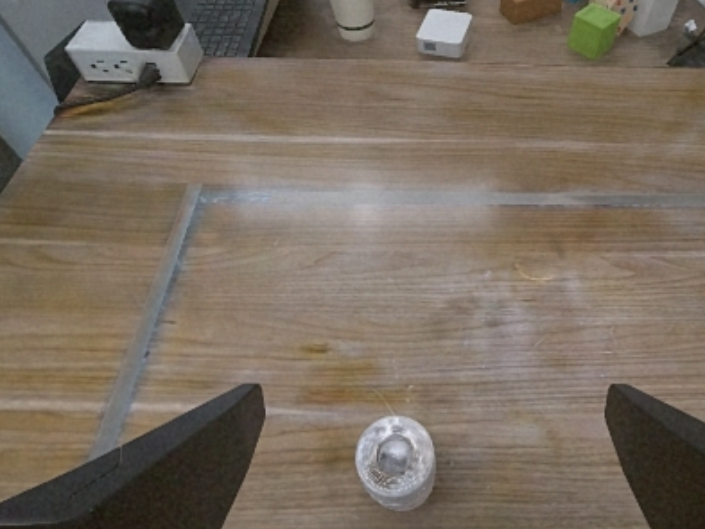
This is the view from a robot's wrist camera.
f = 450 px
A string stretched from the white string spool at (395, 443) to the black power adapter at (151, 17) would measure 594 millimeters.
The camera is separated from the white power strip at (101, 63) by 678 millimeters.
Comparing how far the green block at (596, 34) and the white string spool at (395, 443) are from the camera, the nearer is the white string spool.
